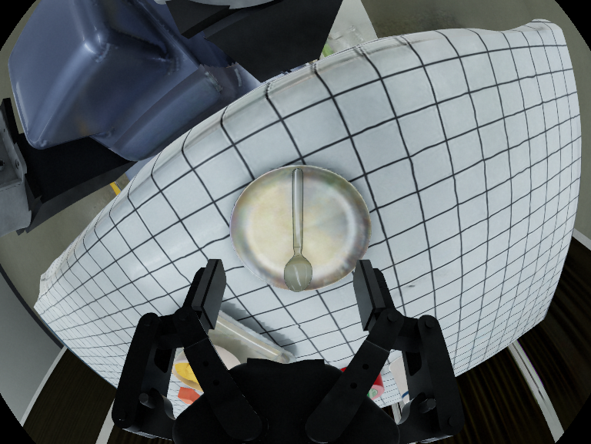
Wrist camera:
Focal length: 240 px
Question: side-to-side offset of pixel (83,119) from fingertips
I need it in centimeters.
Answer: Close to 29.0 centimeters left.

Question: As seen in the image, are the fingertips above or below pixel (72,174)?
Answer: In the image, the fingertips are below pixel (72,174).

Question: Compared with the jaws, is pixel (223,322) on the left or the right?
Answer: I'm going with left.

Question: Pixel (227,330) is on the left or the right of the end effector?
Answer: From what I can see, left.

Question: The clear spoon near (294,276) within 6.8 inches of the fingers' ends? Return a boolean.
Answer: True

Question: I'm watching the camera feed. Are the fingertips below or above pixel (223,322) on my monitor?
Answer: The fingertips appear above pixel (223,322) in the photo.

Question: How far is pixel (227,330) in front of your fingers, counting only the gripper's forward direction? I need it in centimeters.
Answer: I'd say 5.8 centimeters.

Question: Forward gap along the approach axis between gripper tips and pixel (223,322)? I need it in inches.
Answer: Pixel (223,322) is 2.4 inches ahead.

